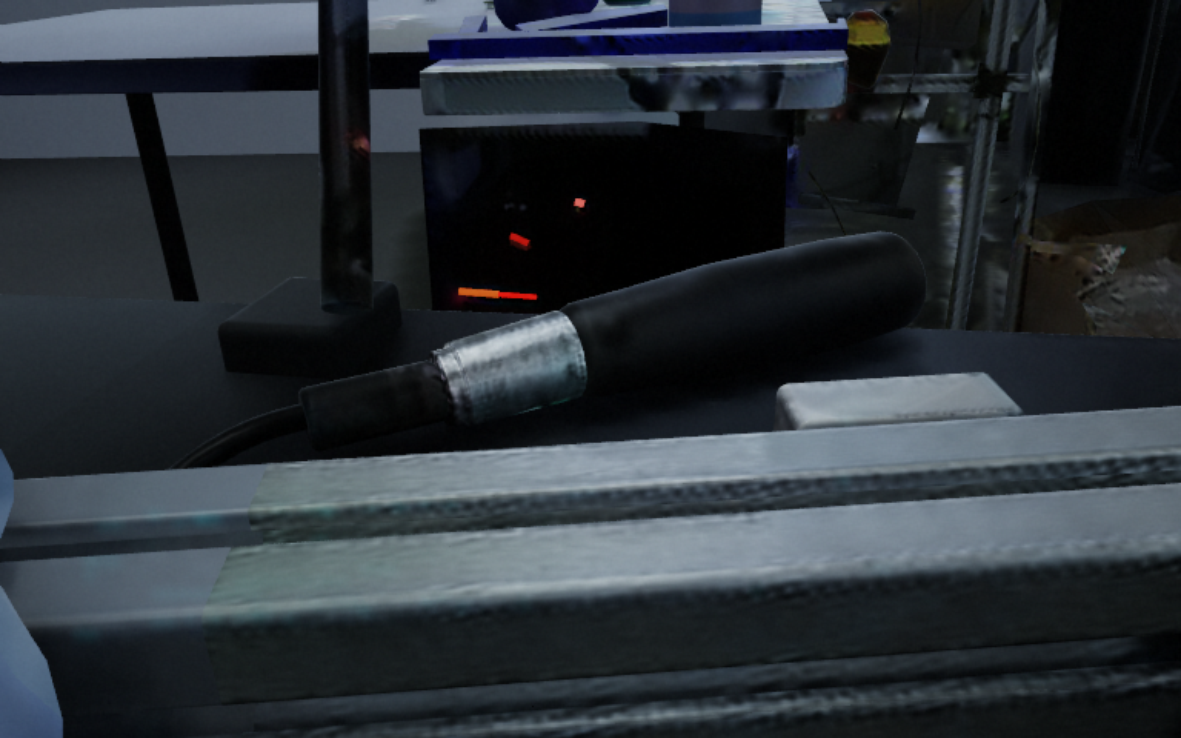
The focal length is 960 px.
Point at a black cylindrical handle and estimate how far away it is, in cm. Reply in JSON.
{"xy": [823, 277], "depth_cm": 29.0}
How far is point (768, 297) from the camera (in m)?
0.28
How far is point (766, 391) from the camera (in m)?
0.29
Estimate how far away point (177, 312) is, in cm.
37.0
